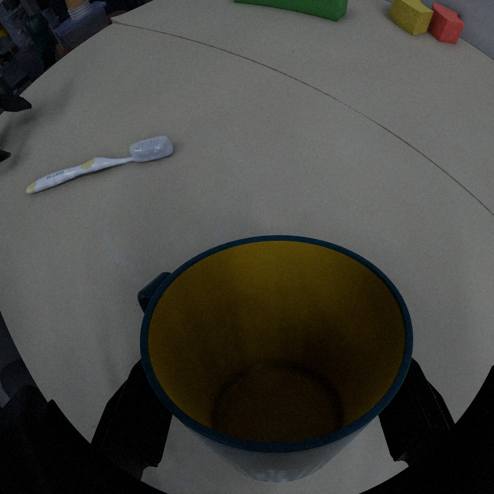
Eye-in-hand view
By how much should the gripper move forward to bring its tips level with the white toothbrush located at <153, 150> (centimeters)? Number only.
14.7

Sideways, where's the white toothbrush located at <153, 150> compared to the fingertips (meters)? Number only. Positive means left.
+0.099

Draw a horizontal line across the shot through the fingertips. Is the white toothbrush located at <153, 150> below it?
no

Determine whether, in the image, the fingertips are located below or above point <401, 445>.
above

